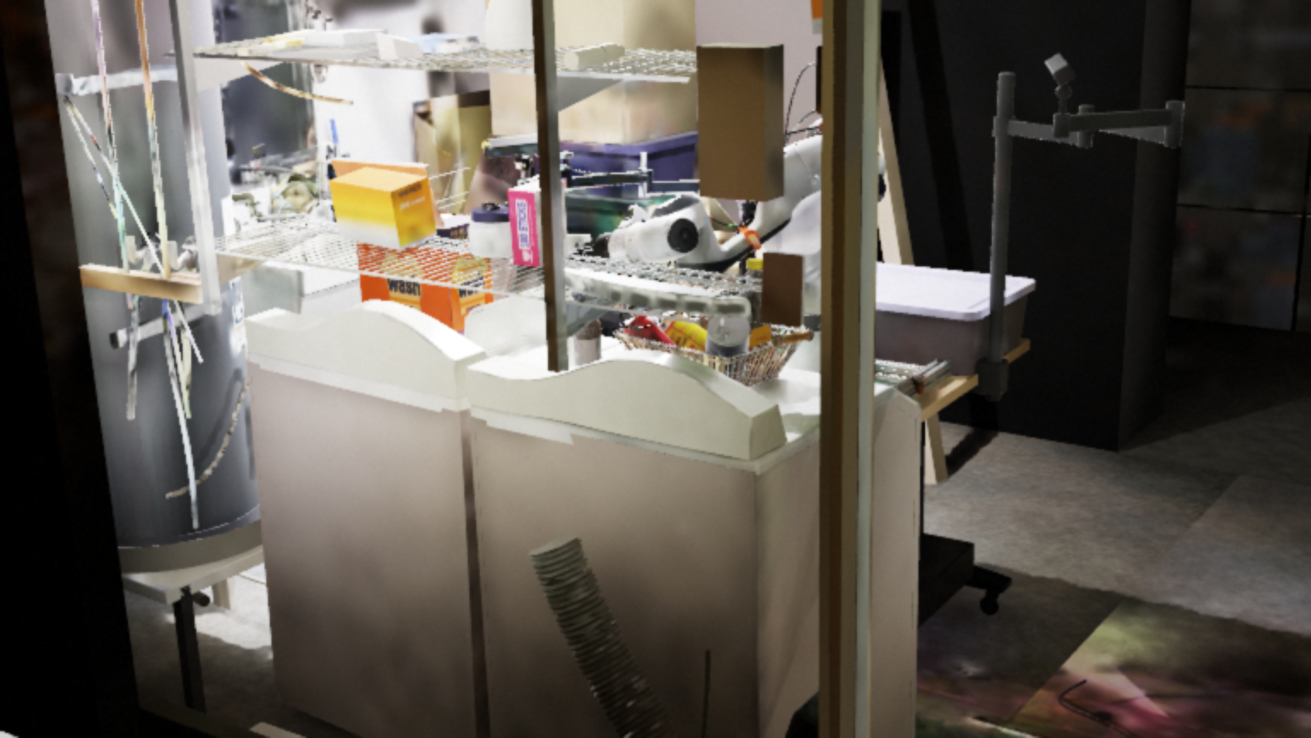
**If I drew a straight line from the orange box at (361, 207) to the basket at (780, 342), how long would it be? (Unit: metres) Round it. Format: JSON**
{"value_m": 0.9}

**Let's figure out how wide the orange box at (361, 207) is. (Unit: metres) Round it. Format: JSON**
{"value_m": 0.2}

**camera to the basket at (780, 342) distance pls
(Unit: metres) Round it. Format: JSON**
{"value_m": 2.9}

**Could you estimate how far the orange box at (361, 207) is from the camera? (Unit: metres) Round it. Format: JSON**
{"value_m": 3.0}

